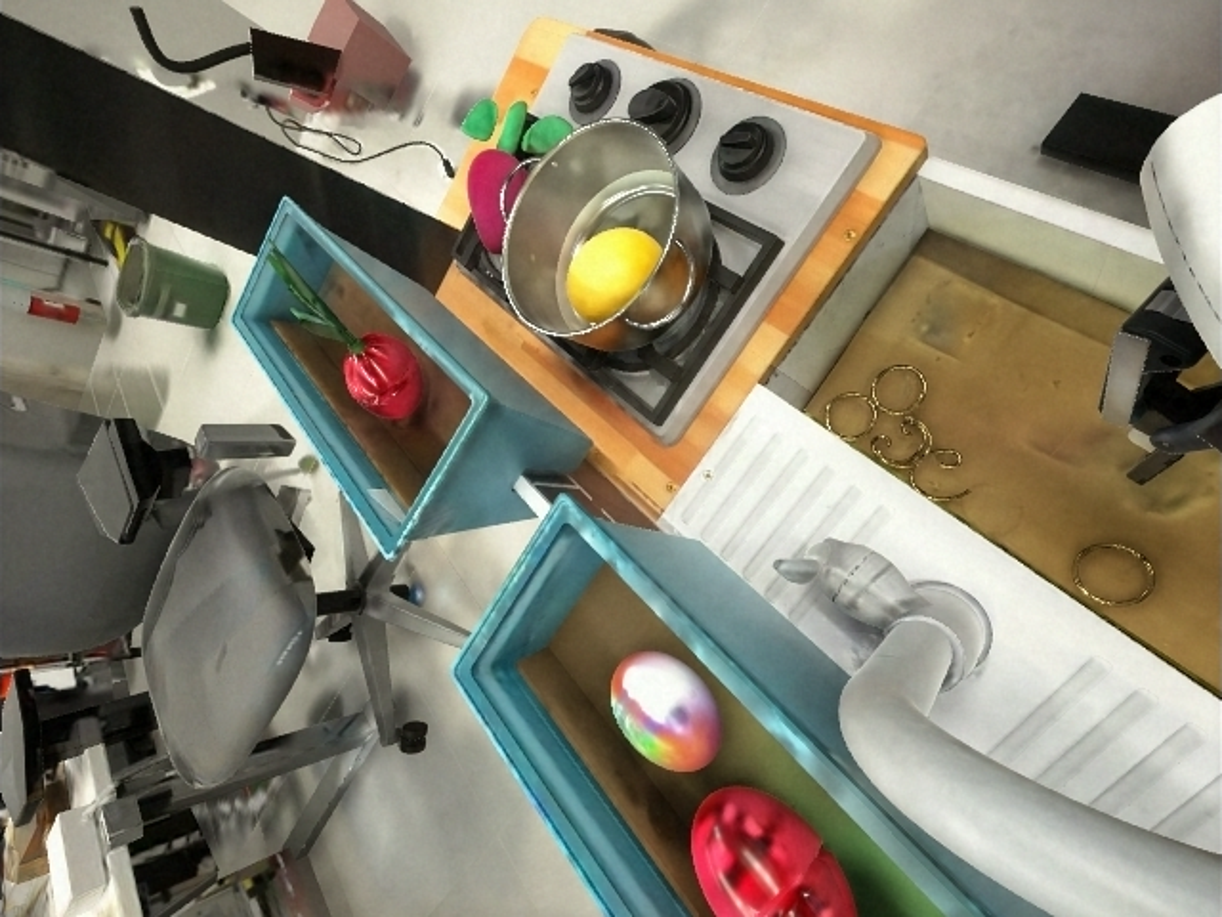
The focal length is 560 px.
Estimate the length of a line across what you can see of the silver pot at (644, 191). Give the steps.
Physical size: about 13.0 cm
Edges: (509, 297), (694, 187)
Size in the image = sqrt((694 - 509)^2 + (297 - 187)^2) = 215 px
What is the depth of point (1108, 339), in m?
0.33
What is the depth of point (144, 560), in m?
1.07
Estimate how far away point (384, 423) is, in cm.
36.6
